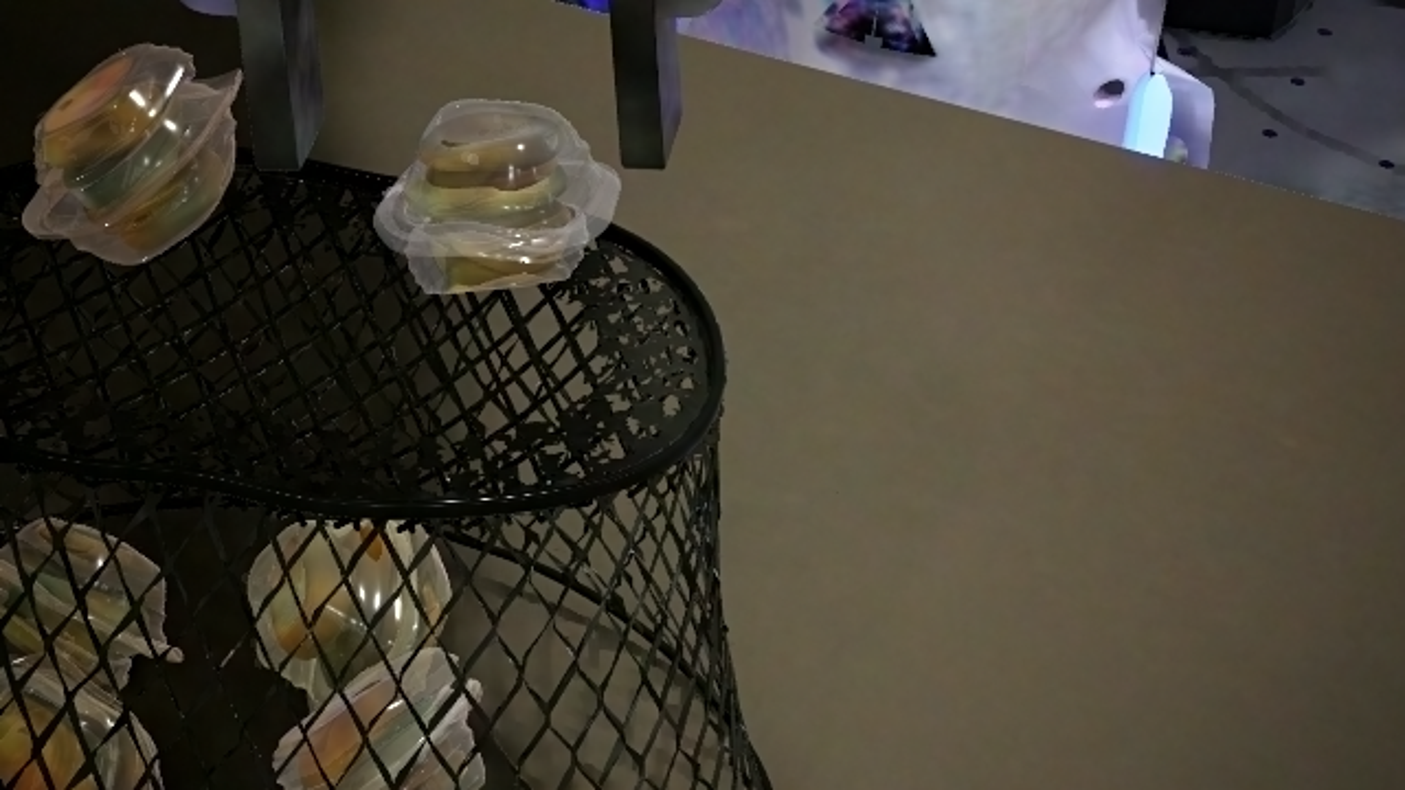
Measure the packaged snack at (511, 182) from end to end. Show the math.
Physical size: about 4.0 cm
Edge pixels: (426, 293), (563, 116)
Size in the image = sqrt((563 - 426)^2 + (293 - 116)^2) = 224 px
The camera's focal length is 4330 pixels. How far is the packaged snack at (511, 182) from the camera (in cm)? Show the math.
Distance from the camera = focal length * physical size / size in the image = 4330 * 4.0 / 224 = 77.3 cm
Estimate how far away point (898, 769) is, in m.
0.860
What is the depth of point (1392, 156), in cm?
143.6
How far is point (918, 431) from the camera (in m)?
0.962
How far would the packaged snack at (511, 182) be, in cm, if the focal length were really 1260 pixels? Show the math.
Distance from the camera = focal length * physical size / size in the image = 1260 * 4.0 / 224 = 22.5 cm
